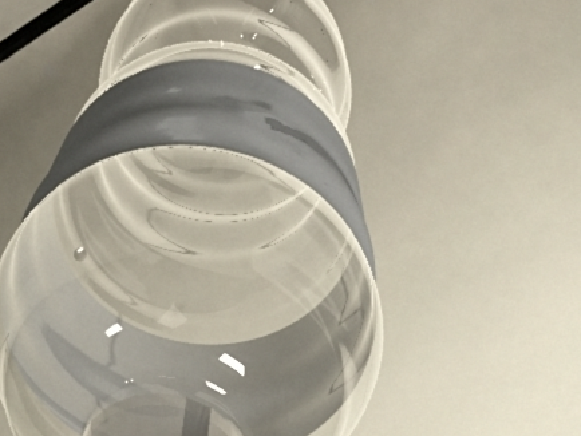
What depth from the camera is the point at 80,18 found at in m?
0.366

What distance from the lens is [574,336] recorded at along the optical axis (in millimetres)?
415

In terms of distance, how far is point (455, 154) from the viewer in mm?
386

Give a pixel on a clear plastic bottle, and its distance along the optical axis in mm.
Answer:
(161,372), 172 mm

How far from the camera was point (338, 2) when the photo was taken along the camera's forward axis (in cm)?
36.4

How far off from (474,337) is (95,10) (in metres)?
0.178

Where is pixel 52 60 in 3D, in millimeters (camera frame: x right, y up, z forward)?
(-78, 52, 372)

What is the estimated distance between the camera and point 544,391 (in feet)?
1.392

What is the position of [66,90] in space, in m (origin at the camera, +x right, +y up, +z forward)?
(-0.075, 0.042, 0.376)

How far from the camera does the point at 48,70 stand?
1.225 feet

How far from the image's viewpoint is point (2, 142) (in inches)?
15.11

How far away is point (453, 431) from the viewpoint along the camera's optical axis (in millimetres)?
432
